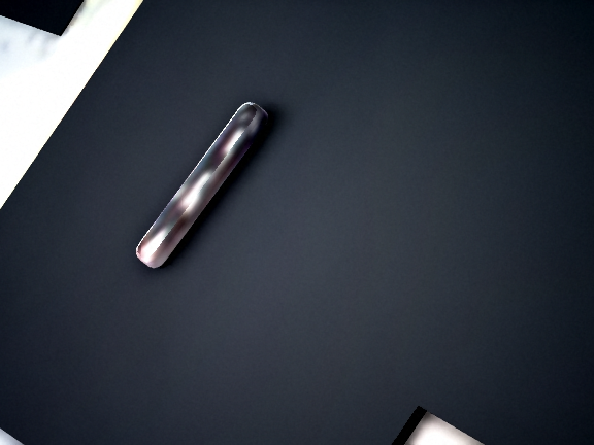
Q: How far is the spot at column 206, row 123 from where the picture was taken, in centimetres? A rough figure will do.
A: 166 centimeters
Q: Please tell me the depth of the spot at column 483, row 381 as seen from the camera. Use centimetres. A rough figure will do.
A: 145 centimeters
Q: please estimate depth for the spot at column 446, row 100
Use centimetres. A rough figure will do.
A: 156 centimeters
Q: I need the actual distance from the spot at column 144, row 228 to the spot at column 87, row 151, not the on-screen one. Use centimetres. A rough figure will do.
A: 8 centimeters
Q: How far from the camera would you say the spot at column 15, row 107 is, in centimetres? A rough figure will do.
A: 178 centimeters
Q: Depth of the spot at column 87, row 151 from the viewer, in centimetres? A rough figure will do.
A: 171 centimeters
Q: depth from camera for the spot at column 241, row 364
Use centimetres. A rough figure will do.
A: 155 centimeters
